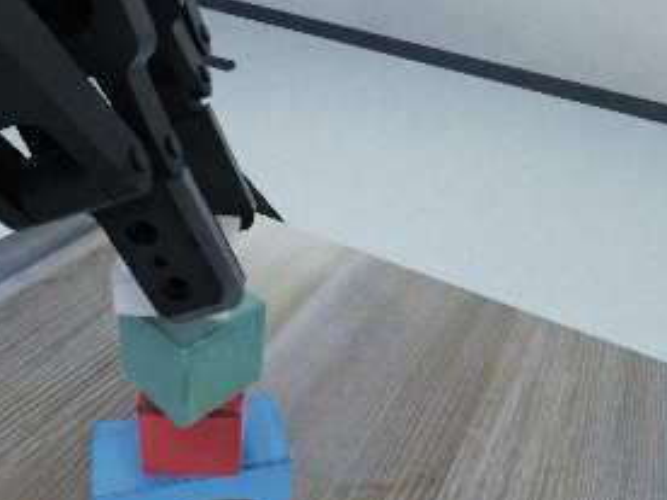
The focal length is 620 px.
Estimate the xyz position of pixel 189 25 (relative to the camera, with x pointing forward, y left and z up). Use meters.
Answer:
(0.172, 0.039, 0.063)

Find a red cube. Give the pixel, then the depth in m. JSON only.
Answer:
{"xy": [165, 452], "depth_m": 0.187}

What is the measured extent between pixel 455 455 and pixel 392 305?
0.124 meters

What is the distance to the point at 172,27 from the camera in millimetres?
151

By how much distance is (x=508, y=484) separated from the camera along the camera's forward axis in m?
0.311

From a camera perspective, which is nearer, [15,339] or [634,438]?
[634,438]

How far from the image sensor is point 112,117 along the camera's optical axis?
10.6 cm

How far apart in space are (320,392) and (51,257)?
21.5cm

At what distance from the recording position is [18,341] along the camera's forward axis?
0.365m

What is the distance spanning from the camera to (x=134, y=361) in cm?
17.7

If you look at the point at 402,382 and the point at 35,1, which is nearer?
the point at 35,1

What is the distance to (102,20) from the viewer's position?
11.2cm

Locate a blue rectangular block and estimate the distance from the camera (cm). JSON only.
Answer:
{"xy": [267, 469], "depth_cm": 20.3}

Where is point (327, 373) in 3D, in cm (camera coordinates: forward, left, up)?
(36.5, 0.1, -7.2)

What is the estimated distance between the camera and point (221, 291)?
0.487 feet

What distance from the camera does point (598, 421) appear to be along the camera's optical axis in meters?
0.351

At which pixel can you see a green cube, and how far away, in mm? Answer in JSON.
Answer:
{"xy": [180, 375], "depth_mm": 161}

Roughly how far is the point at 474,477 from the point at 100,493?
0.632 feet

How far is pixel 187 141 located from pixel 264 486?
0.115 metres
